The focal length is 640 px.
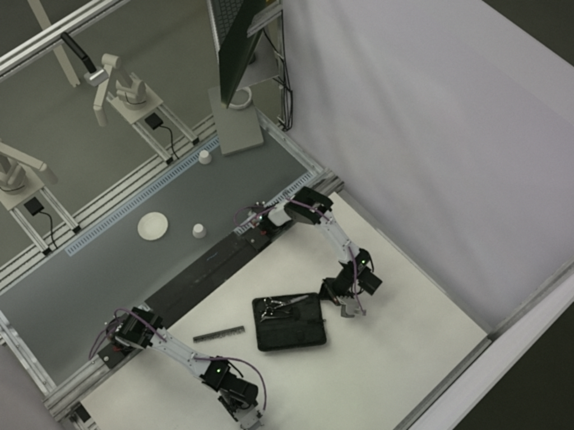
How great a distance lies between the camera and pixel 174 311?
2.127 meters

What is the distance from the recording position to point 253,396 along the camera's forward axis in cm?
177.1

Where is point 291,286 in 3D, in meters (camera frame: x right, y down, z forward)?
(0.016, 0.242, 2.157)

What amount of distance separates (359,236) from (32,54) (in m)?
1.263

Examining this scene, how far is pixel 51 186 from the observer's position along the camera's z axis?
3.194 metres

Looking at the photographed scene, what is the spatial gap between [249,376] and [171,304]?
14.12 inches

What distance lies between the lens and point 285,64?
6.715 ft

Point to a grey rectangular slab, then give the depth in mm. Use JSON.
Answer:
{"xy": [245, 136], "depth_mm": 2392}

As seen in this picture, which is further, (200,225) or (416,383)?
(200,225)

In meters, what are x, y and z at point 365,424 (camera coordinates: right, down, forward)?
(0.243, 0.645, 1.963)

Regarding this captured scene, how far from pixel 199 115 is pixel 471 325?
6.198ft

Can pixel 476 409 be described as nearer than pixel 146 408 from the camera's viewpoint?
No

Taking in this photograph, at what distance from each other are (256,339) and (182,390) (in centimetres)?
28.2

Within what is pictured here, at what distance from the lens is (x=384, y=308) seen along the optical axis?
2.121 m

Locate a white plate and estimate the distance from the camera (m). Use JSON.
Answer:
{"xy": [147, 229], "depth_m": 2.252}

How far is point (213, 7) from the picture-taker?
2236mm

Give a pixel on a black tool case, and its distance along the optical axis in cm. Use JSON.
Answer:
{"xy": [309, 322], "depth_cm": 209.4}

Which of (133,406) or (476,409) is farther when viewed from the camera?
(476,409)

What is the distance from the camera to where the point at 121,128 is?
131.44 inches

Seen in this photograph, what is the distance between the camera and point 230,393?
177.7 centimetres
